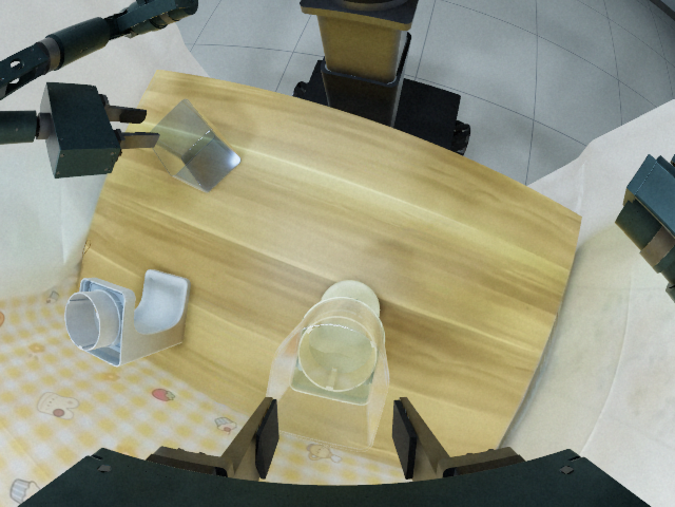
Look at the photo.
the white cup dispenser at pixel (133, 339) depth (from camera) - 40.7 centimetres
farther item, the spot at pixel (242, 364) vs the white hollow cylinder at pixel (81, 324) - the spot at pixel (242, 364)
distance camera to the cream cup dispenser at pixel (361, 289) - 53.6 centimetres
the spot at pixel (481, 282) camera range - 53.3 centimetres
